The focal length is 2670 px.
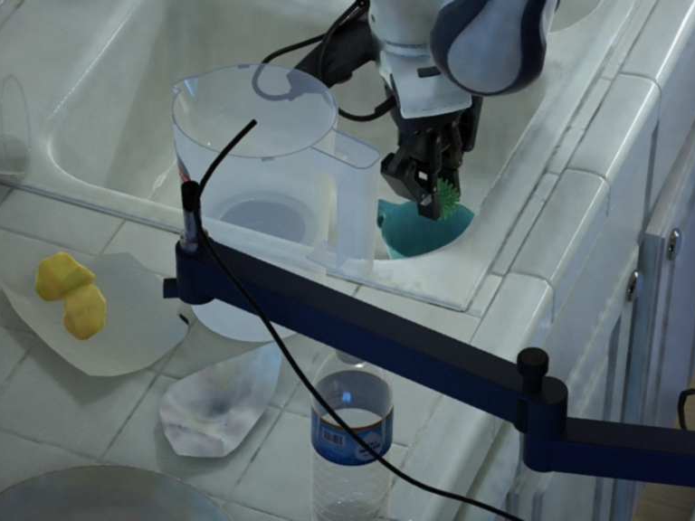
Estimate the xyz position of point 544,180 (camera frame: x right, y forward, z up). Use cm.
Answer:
(17.8, 241.3, 7.2)

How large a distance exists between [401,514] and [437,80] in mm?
445

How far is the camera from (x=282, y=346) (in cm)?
155.1

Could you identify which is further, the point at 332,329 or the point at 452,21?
the point at 452,21

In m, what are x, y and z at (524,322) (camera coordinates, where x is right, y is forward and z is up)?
(0.150, 2.266, -0.053)

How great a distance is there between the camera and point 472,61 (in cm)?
224.1

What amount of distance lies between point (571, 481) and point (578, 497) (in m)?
0.07

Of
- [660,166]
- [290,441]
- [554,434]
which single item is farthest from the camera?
[660,166]

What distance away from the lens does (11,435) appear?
2.16 meters

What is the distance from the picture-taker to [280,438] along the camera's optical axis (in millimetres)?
2160

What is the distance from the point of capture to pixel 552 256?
2329 mm

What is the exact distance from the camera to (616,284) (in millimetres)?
2629

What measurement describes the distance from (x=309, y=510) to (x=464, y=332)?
245 mm

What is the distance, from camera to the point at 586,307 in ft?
8.18

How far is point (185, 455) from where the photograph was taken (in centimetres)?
211.4

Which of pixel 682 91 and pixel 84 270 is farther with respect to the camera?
pixel 682 91

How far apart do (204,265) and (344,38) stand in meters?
0.90
